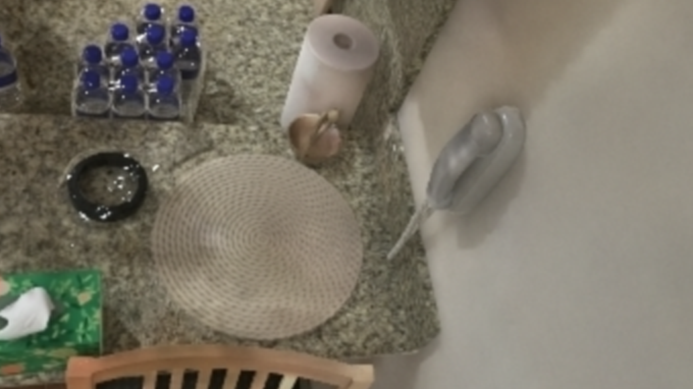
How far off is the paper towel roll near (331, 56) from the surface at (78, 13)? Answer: 0.64 m.
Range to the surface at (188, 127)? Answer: 1.31 m.
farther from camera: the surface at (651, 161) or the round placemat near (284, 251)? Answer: The round placemat near (284, 251).
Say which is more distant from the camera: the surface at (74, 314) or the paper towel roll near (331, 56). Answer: The paper towel roll near (331, 56).
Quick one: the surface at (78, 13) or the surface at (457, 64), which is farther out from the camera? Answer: The surface at (78, 13).
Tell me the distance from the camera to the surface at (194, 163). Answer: 1.27 m.
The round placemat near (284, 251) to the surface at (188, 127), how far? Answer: 0.32 m.
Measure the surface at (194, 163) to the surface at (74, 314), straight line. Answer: 0.38 m.
